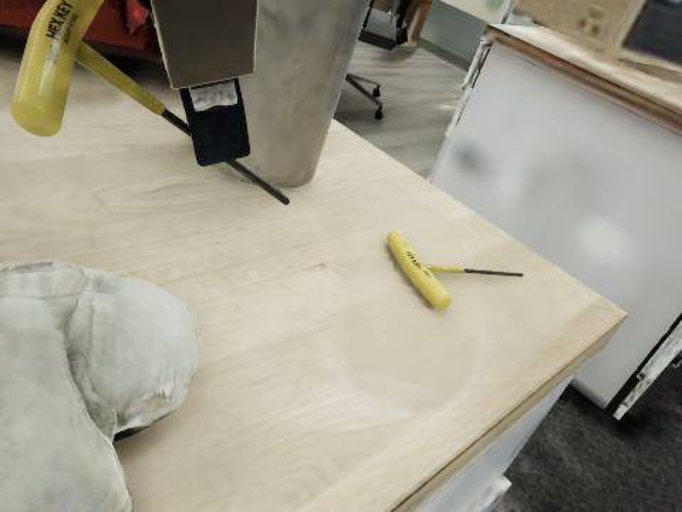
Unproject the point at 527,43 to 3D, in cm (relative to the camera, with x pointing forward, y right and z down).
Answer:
(158.7, 48.4, -55.1)

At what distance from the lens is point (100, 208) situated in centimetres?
38.1

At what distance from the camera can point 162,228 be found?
38.5cm

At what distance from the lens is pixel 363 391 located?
0.320 metres

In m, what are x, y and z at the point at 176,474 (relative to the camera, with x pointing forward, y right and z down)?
(0.246, -0.067, 0.089)

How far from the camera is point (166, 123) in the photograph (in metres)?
0.515

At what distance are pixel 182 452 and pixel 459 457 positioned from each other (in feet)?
0.459

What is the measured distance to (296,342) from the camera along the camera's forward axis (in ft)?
1.102

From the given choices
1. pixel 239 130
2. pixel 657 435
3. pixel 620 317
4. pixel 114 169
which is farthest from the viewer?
pixel 657 435

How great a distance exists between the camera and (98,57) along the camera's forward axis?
0.203 metres

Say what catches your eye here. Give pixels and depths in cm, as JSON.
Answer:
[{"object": "hex key", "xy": [41, 84], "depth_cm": 17.6}]

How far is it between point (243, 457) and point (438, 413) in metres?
0.113

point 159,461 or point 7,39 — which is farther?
point 7,39

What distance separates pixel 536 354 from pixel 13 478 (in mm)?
317

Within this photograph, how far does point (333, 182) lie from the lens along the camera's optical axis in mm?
519

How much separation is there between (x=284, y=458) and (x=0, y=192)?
0.242 metres

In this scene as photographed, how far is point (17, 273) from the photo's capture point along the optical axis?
251mm

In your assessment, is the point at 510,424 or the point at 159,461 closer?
the point at 159,461
